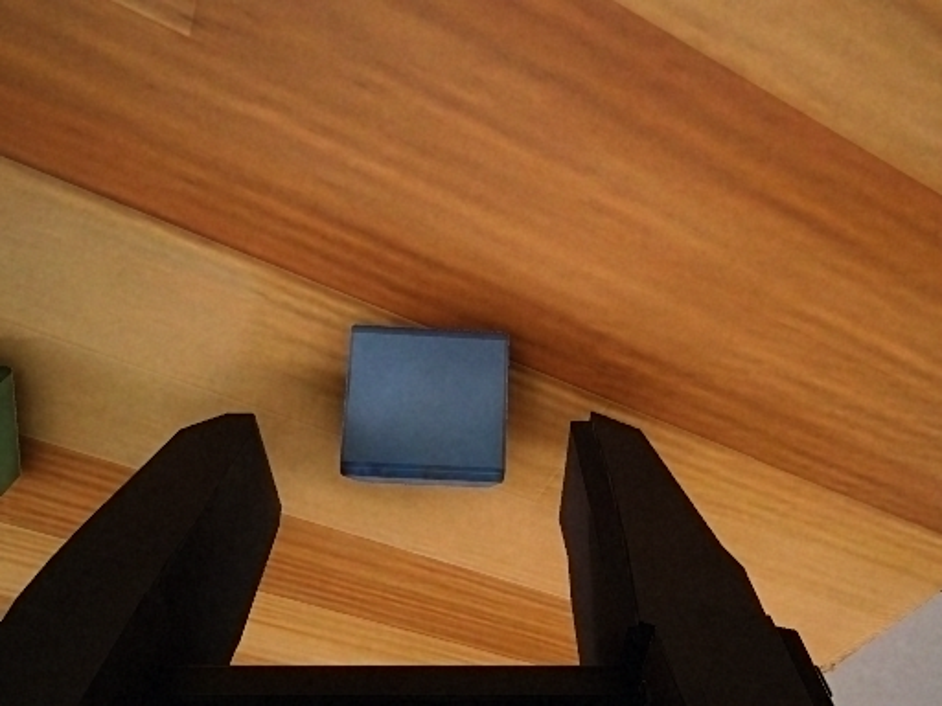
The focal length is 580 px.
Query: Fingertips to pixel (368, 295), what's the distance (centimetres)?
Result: Distance is 3.2 centimetres.
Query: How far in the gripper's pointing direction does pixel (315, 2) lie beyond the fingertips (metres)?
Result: Roughly 0.020 metres ahead of the tips.
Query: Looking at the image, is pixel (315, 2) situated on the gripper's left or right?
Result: Left, as far as I can tell.
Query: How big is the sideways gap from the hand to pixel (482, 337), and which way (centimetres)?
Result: 1.1 centimetres right to line up with pixel (482, 337).
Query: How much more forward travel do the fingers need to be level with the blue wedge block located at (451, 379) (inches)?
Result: Something like 0.4 inches.
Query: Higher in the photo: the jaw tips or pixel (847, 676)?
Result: In the photo, the jaw tips appear higher than pixel (847, 676).
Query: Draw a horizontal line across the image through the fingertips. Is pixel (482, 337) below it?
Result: No.
